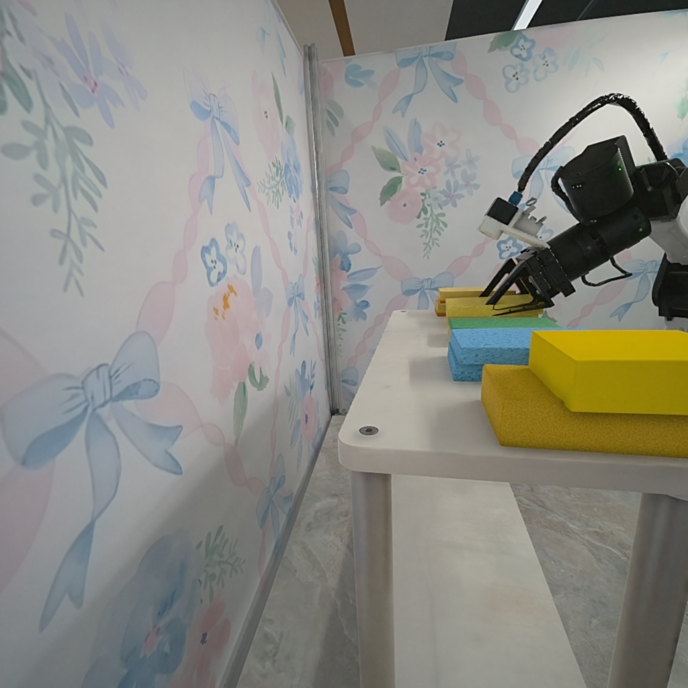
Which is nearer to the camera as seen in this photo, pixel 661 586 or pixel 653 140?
pixel 661 586

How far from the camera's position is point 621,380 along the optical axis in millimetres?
168

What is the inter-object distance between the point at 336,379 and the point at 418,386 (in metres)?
0.811

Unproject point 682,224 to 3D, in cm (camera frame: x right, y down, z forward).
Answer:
(45.4, -16.1, 48.6)

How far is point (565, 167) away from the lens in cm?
43.3

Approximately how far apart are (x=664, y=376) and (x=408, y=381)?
164 mm

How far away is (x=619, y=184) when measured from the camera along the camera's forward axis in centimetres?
39.9

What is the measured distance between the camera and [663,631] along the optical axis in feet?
0.636

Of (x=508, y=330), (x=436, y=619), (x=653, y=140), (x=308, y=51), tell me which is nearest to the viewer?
(x=508, y=330)

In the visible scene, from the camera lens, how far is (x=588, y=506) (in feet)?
2.104

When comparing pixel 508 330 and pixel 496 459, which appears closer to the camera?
pixel 496 459

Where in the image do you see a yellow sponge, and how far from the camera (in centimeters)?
(621,367), 16.7 centimeters

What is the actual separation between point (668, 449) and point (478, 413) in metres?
0.092

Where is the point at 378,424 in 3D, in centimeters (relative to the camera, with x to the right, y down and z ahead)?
(2.2, 5.0, 22.5)

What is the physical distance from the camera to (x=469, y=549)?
0.480 m

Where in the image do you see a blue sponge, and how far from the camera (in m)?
(457, 368), 0.291 m

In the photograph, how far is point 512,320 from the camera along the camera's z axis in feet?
1.404

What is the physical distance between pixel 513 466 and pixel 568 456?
27mm

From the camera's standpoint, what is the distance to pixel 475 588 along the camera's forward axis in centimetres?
42.5
